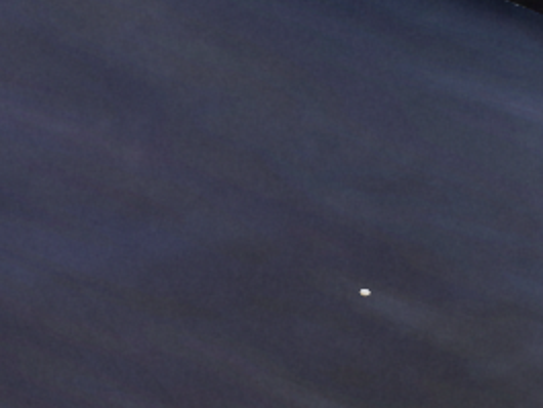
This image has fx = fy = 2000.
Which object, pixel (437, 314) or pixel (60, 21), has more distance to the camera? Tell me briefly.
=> From the camera's viewpoint, the farther of pixel (437, 314) and pixel (60, 21) is pixel (60, 21).
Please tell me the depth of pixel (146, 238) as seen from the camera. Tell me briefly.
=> Measured from the camera, pixel (146, 238) is 15.3 inches away.
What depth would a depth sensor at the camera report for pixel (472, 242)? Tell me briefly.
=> Relative to the camera, pixel (472, 242) sits at a depth of 14.9 inches.
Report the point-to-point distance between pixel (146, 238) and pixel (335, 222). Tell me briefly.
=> The distance from pixel (146, 238) to pixel (335, 222) is 1.4 inches.
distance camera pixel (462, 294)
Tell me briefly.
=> In this image, the depth of pixel (462, 294) is roughly 14.6 inches.
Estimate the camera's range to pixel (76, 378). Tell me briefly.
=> Seen from the camera, pixel (76, 378) lies at a depth of 14.6 inches.
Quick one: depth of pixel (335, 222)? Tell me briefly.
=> In camera coordinates, pixel (335, 222) has a depth of 15.2 inches.
